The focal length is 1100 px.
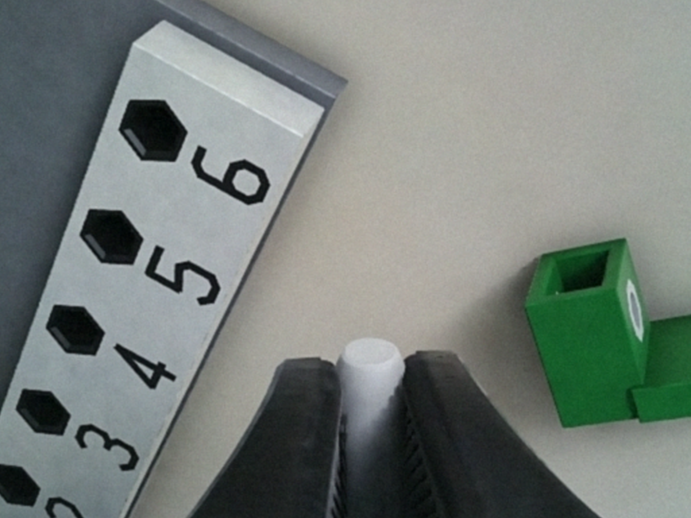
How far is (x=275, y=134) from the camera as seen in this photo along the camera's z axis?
7.50 inches

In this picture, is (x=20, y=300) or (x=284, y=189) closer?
(x=284, y=189)

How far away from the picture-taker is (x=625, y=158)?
0.658 feet

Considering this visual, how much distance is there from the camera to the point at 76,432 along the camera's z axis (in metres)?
0.241

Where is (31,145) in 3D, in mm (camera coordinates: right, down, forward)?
(-64, -23, 222)

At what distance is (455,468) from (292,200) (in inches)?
5.29

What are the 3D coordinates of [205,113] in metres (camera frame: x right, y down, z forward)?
(-0.025, -0.026, 0.192)

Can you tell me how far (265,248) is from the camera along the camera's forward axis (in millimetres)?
229

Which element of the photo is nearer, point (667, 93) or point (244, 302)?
point (667, 93)

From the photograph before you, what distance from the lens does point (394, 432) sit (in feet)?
0.385

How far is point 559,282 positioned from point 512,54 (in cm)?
4.5

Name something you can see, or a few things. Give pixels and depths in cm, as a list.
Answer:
- green bracket [663,362]: 19.9 cm

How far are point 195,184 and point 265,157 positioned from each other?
0.016 metres

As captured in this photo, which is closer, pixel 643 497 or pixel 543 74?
pixel 543 74

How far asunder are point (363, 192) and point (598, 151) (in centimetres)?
4.7

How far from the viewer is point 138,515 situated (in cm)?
28.4

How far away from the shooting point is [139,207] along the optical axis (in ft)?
0.676

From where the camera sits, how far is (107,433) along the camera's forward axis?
238 millimetres
